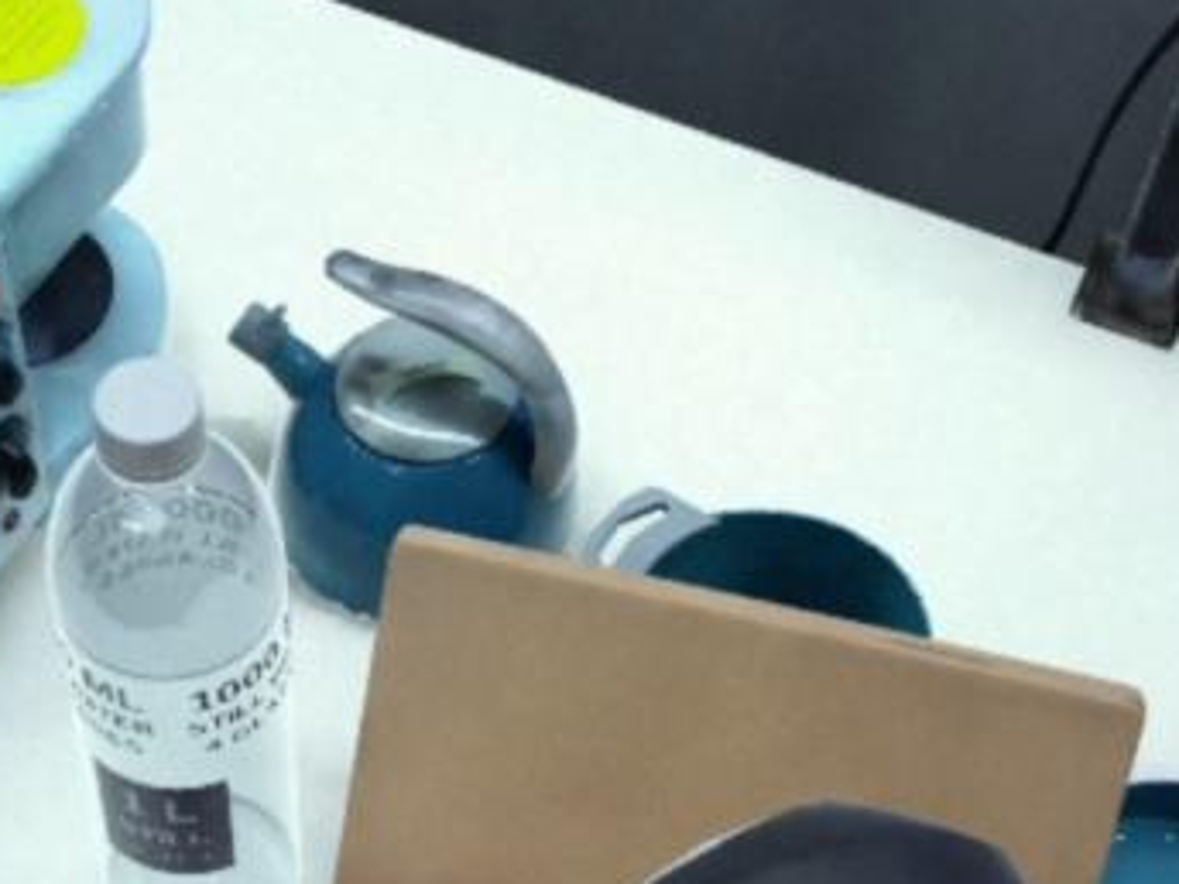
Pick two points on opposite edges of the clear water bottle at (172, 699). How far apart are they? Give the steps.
Real size ≈ 6.9 cm
Opposite edges: (72, 706), (290, 693)
Apparent size = √((290 - 72)² + (706 - 693)²) = 218 px
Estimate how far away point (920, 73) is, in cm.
167.4
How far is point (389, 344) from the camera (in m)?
1.02
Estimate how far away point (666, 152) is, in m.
1.17
